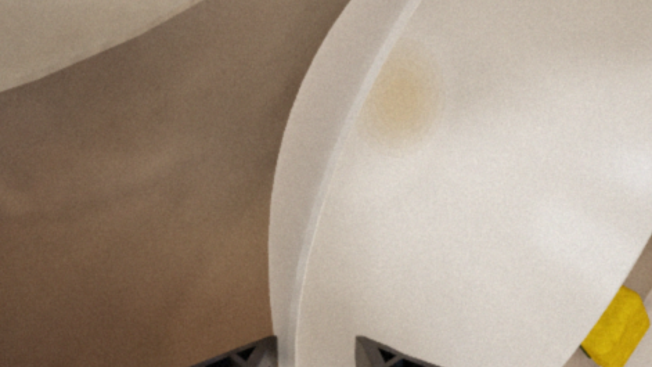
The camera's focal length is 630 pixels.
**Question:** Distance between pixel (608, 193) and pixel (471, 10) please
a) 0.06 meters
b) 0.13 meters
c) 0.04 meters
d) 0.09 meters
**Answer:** d) 0.09 meters

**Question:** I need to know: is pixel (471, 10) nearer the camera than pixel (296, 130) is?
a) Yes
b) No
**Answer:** b) No

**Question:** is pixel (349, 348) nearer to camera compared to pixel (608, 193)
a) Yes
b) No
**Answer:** a) Yes

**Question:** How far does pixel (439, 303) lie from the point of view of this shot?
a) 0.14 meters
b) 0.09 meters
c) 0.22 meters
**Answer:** c) 0.22 meters

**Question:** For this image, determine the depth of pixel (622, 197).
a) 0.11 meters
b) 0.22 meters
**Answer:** b) 0.22 meters

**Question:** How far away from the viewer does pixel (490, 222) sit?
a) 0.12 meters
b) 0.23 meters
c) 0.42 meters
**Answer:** b) 0.23 meters

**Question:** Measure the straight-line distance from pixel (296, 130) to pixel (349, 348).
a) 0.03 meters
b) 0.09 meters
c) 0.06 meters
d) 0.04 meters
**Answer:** b) 0.09 meters

